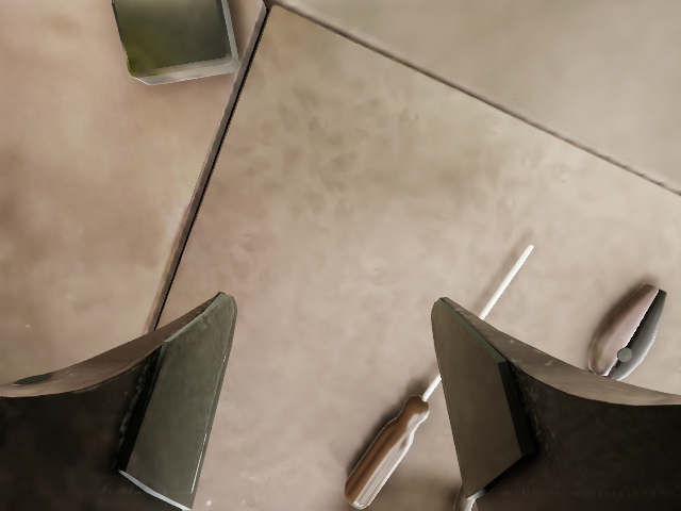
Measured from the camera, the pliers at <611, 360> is 20.8cm away.
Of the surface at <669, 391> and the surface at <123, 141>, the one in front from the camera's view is the surface at <123, 141>.
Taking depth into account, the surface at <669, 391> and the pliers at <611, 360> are 5.4cm apart.
